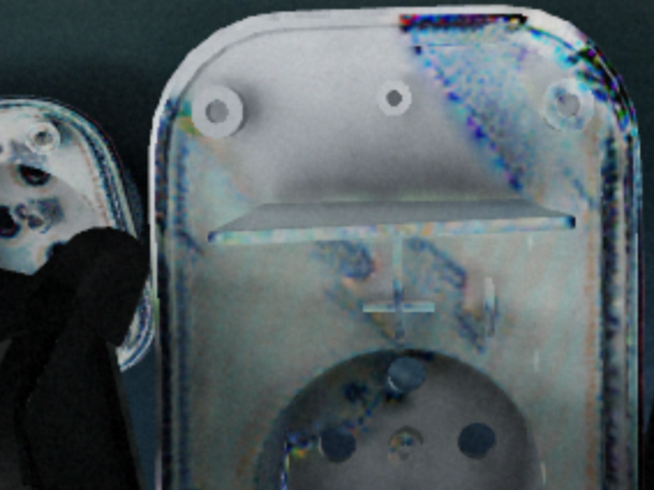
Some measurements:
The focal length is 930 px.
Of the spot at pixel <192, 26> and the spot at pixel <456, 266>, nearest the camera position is the spot at pixel <456, 266>.
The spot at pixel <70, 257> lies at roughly 0.101m from the camera.
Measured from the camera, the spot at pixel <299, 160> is 0.110m away.
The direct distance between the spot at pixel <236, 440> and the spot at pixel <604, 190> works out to 0.053m.
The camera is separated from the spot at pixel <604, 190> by 0.107m.
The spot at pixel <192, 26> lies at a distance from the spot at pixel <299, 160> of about 0.075m.
